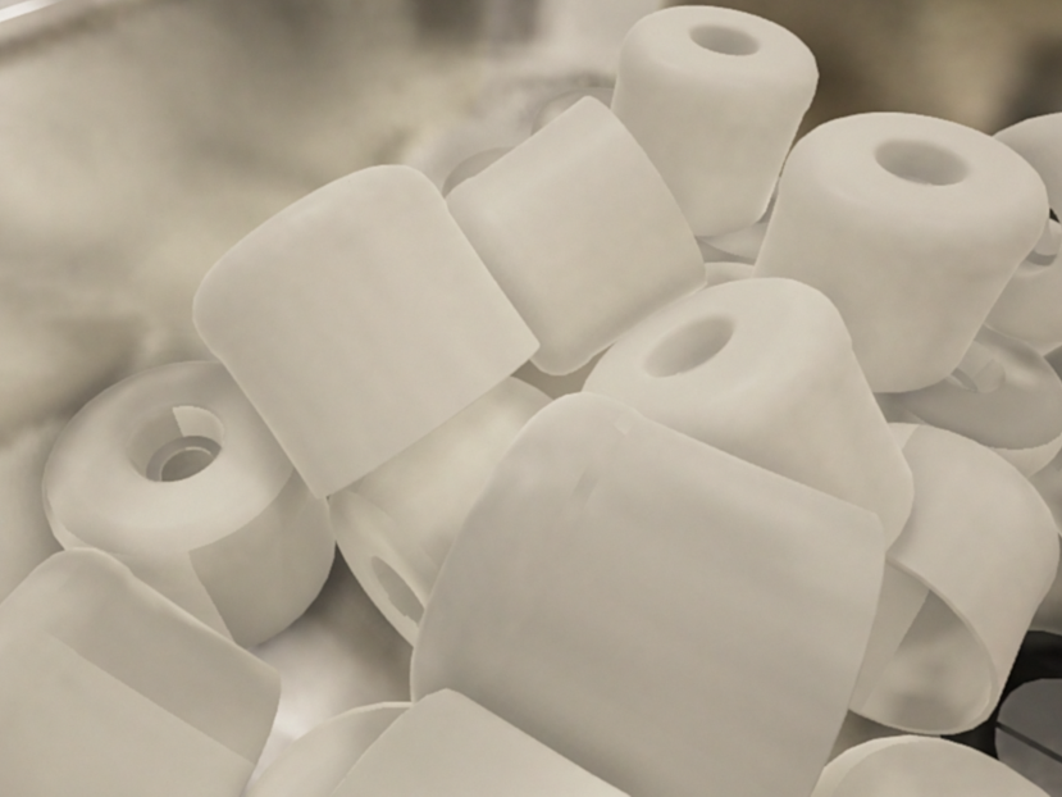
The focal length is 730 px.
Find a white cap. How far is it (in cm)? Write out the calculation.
Pixel: (360, 327)
Edges: (246, 395), (471, 245)
Apparent span = sqrt((471 - 246)^2 + (395 - 245)^2) = 270 px
Physical span: about 5.2 cm
Distance from the camera = focal length * physical span / apparent span = 730 * 5.2 / 270 = 14.1 cm
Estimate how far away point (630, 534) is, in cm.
9.0
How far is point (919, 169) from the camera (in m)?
0.178
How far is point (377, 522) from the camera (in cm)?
14.9
